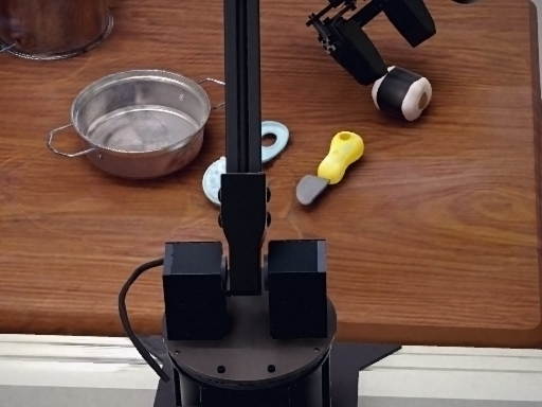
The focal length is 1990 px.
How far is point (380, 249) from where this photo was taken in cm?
136.9

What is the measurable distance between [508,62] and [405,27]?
0.10 metres

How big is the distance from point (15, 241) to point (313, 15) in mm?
267

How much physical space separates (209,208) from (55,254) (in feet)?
0.38

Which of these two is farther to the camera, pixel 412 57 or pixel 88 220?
pixel 412 57

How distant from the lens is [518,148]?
1.45 meters

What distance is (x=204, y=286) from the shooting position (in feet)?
3.65

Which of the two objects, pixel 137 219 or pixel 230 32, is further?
pixel 137 219

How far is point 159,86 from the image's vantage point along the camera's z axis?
148.7 cm

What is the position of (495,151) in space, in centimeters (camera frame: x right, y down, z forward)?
(16.4, -3.8, 145.2)

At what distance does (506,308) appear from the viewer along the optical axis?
1.32m

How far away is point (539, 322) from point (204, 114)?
300 mm

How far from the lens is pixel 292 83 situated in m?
1.52

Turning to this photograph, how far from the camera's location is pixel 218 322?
3.699 ft

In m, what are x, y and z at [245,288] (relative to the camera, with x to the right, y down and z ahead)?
(-0.014, 0.047, 1.106)

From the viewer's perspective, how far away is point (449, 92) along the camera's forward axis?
4.950 feet

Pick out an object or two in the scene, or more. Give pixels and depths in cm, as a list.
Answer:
- black white cylinder (414,95): 146.5 cm
- yellow knife (346,142): 143.2 cm
- light blue brush (272,153): 145.0 cm
- silver pot (105,118): 148.9 cm

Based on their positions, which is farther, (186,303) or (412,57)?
(412,57)
